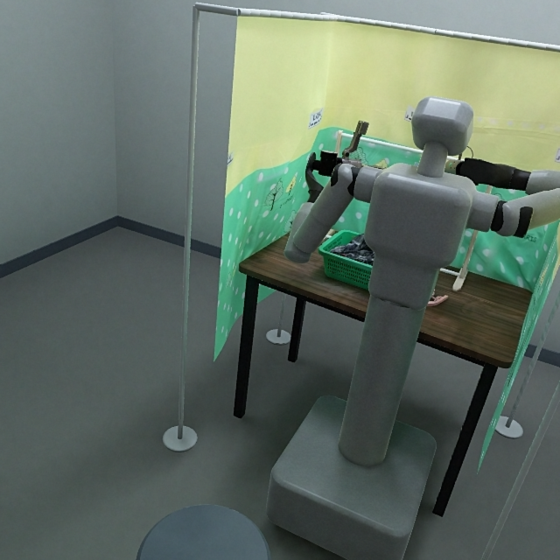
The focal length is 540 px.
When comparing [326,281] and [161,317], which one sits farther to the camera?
[161,317]

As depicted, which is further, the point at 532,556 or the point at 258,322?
the point at 258,322

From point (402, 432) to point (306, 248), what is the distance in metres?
0.830

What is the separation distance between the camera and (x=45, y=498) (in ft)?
6.286

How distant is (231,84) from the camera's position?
10.633 feet

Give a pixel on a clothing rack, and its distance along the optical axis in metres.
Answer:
(456, 285), 2.069 metres

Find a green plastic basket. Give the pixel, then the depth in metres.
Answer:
(339, 240), 2.141 metres

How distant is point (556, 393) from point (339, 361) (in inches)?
58.26

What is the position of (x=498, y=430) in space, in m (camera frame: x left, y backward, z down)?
(-0.999, -2.489, 0.691)

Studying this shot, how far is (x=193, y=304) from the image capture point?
318.1 centimetres

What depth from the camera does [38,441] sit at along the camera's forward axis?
7.023ft

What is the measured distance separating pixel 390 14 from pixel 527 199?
5.648ft

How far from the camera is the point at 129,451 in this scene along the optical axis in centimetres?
214.6

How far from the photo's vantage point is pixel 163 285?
3.340 m

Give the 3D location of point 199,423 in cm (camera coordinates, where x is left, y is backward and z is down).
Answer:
(34.3, -233.1, 61.3)

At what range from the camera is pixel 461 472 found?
2247 mm

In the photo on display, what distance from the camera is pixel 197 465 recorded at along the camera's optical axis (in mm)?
2122

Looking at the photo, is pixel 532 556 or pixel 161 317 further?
pixel 161 317

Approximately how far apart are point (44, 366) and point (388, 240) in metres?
1.829
